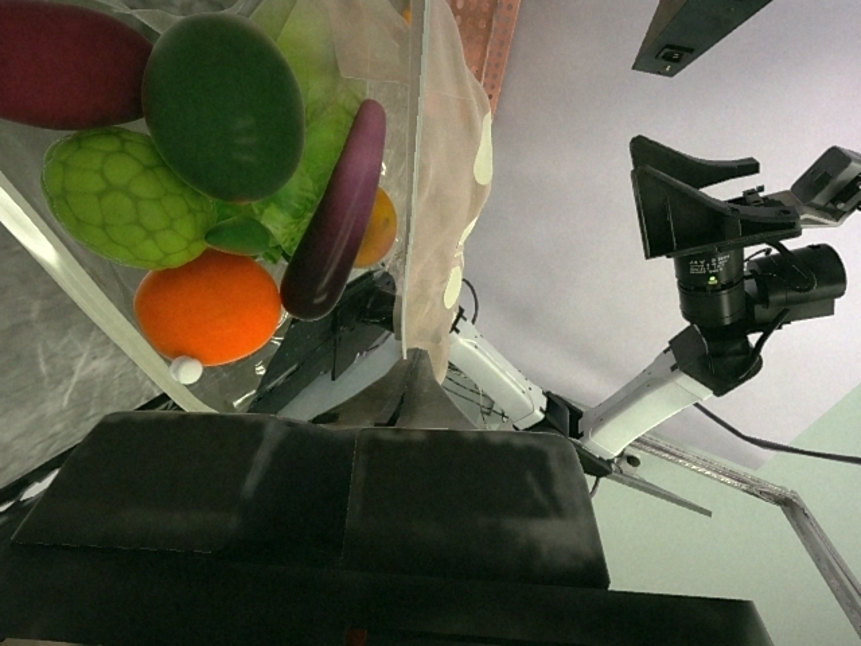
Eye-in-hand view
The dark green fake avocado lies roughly 124 millimeters from the fingertips.
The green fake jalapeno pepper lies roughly 125 millimeters from the fingertips.
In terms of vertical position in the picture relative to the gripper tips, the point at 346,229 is further up.
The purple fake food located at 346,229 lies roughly 125 millimeters from the fingertips.
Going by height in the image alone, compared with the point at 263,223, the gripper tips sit lower.
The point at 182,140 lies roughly 128 millimeters from the fingertips.
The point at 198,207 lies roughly 134 millimeters from the fingertips.
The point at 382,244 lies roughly 165 millimeters from the fingertips.
